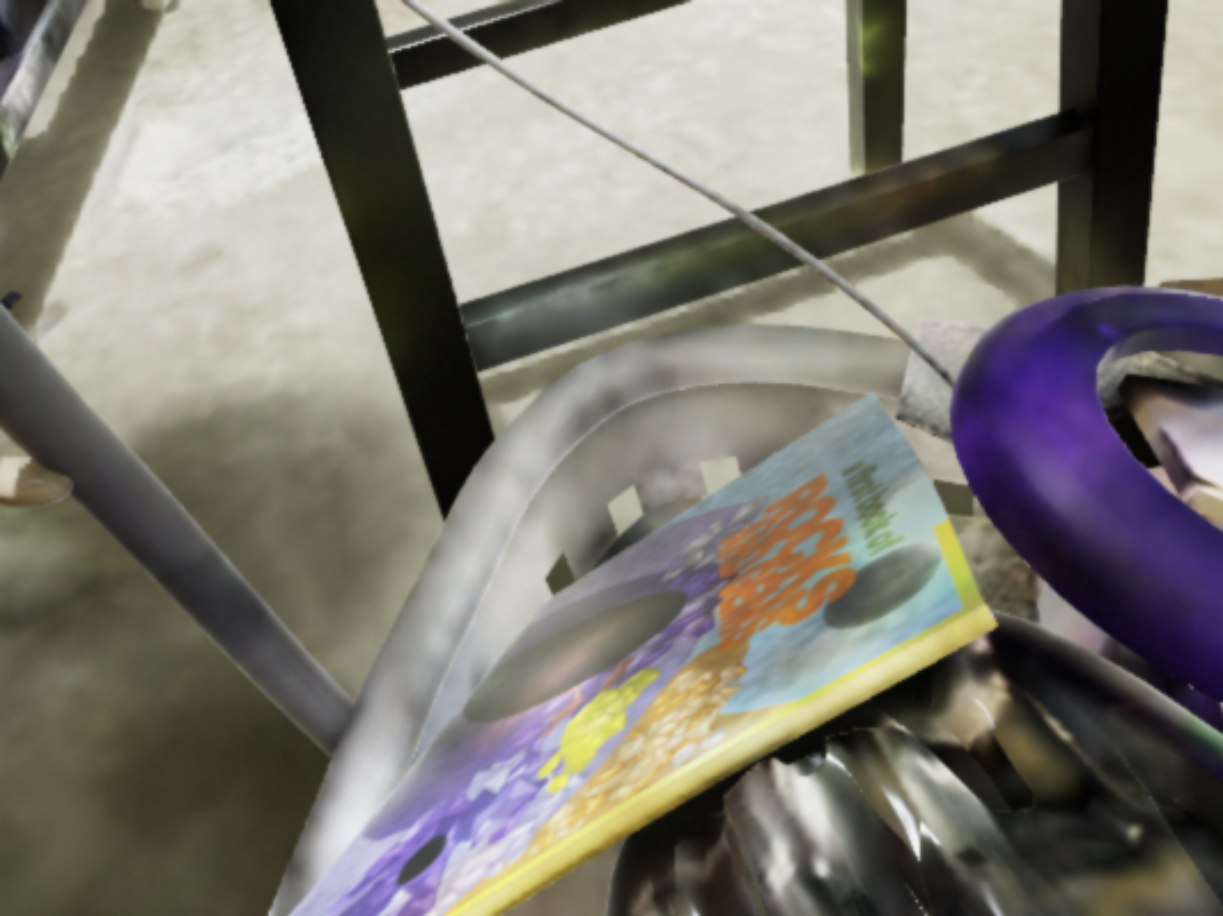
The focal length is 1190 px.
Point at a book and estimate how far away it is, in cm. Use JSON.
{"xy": [840, 595], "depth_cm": 34.0}
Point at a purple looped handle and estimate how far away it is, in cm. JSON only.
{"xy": [1072, 531], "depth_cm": 32.5}
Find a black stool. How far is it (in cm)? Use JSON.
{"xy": [400, 255], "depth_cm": 50.1}
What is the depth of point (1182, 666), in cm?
30.9
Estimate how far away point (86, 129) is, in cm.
117.7
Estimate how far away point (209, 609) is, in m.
0.391
